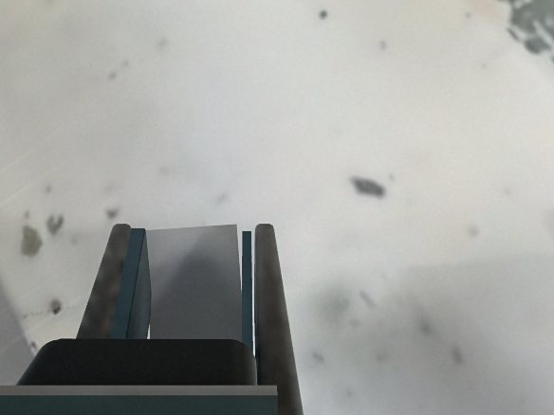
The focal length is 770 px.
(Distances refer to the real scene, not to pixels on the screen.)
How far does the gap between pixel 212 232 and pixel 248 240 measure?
0.018 meters

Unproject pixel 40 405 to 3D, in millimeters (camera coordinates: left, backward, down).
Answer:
(20, -65, 17)

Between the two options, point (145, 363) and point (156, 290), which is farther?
point (156, 290)

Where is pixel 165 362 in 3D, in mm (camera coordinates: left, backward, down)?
(11, -77, 15)

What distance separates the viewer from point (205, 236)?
6.96 inches

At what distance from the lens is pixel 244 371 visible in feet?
0.249

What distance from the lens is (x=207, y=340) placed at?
0.270ft

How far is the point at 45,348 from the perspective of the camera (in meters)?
0.080

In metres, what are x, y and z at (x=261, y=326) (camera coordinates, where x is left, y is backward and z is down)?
(0.003, -0.138, 0.021)

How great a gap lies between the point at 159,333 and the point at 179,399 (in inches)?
4.21

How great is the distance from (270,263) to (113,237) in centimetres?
3.3

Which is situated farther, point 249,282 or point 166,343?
point 249,282

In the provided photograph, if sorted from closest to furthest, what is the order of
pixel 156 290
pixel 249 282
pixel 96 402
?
pixel 96 402 → pixel 249 282 → pixel 156 290

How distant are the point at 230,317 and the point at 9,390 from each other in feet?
0.352

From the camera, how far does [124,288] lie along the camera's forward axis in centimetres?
14.6

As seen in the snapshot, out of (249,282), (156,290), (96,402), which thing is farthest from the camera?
(156,290)

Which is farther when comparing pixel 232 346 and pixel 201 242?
pixel 201 242

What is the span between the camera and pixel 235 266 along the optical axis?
6.90 inches

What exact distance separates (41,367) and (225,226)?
10.4 cm

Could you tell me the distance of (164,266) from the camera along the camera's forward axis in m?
0.175

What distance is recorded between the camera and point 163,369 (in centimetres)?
7.5

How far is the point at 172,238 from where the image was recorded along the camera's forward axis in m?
0.176
